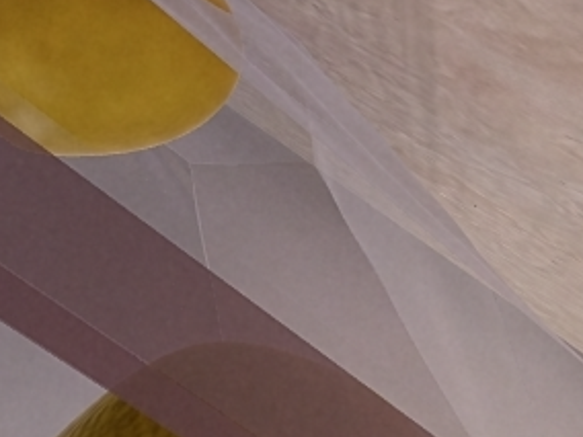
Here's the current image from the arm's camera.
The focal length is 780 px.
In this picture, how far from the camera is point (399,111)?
16.2in.
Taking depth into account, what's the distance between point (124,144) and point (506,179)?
9.5in.
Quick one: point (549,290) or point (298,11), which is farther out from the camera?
Point (549,290).
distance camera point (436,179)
19.0in.
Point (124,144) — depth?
8.6in.
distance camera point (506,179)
16.0in.
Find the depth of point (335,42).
14.7in.
